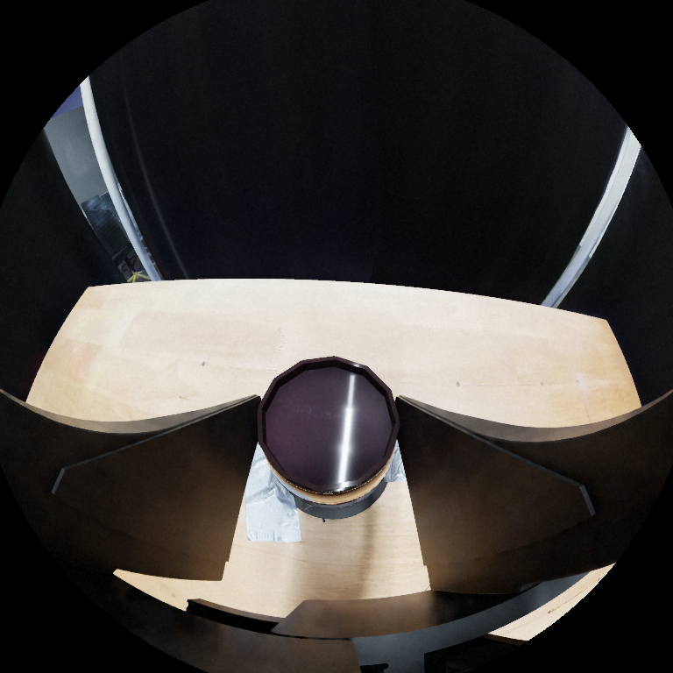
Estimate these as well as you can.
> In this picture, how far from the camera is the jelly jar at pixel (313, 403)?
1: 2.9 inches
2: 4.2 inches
2: 4.2 inches
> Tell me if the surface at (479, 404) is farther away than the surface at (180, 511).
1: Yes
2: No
1: Yes
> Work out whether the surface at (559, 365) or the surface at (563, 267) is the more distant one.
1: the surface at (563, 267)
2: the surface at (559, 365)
1: the surface at (563, 267)
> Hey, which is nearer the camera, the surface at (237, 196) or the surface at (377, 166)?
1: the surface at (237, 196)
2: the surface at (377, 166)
2: the surface at (377, 166)
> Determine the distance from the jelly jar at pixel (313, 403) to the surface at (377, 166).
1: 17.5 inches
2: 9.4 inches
1: 17.5 inches
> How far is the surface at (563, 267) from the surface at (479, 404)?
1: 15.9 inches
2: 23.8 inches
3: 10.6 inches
2: 23.8 inches
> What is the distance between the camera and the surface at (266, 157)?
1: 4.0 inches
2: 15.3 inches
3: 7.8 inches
2: 15.3 inches
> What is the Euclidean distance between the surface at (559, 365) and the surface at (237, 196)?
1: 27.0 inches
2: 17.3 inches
1: 27.0 inches
